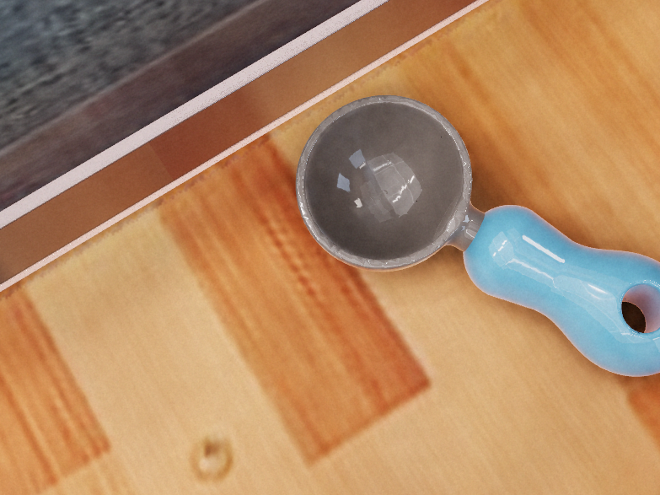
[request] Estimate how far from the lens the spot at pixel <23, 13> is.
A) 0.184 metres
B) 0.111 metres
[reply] A
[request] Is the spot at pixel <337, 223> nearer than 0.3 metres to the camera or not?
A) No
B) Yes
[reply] B
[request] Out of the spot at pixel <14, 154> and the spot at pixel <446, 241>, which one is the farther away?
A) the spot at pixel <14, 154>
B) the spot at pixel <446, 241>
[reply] A
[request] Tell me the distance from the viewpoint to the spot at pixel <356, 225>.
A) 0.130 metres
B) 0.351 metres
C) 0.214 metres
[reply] C
